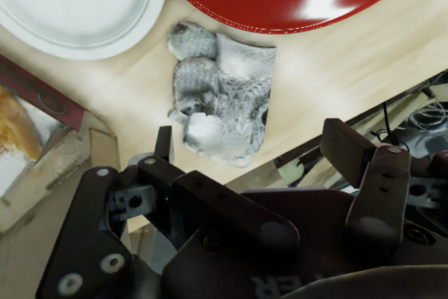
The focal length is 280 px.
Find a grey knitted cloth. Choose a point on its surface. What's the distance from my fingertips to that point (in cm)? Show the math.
Where the fingertips would meet: pixel (243, 127), depth ~ 17.0 cm
Grey knitted cloth: pixel (206, 88), depth ~ 29.7 cm
Forward = object depth - fingertip depth = 29.7 - 17.0 = 12.7 cm
Right of the fingertips ~ -1.2 cm
Down from the fingertips ~ -4.2 cm
Distance = sqrt(forward**2 + right**2 + down**2) = sqrt(12.7**2 + (-1.2)**2 + (-4.2)**2) = 13.4 cm
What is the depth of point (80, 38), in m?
0.249
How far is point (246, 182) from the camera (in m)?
1.574
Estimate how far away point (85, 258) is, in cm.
7.1
